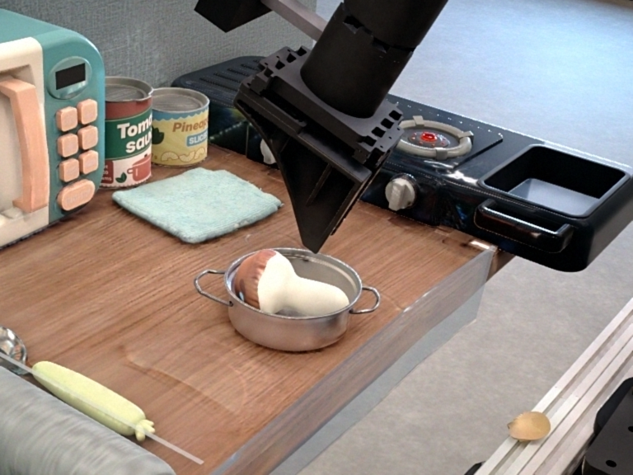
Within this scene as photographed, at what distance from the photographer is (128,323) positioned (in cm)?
68.9

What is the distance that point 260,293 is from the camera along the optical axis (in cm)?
68.1

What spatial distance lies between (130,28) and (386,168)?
0.300 m

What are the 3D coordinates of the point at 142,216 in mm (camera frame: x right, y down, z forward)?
(-146, -18, 823)

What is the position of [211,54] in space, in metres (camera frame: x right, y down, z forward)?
(-0.117, -0.203, 1.089)

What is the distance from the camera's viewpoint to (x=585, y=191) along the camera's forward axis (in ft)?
3.050

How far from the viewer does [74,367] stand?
638mm

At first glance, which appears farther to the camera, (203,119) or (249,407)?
(203,119)

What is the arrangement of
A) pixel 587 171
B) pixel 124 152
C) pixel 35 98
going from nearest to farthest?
pixel 35 98
pixel 124 152
pixel 587 171

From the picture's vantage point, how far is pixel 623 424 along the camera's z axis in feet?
1.943

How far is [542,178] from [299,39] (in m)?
0.413

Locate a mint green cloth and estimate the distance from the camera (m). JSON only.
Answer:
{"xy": [199, 207], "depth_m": 0.839}

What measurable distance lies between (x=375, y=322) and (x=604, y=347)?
0.170 m

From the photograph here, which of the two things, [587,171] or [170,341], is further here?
[587,171]

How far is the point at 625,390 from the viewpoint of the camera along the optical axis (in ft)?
2.132

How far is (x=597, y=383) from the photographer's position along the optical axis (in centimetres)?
67.1

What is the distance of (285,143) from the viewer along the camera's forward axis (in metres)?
0.643

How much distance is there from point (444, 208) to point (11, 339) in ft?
1.276
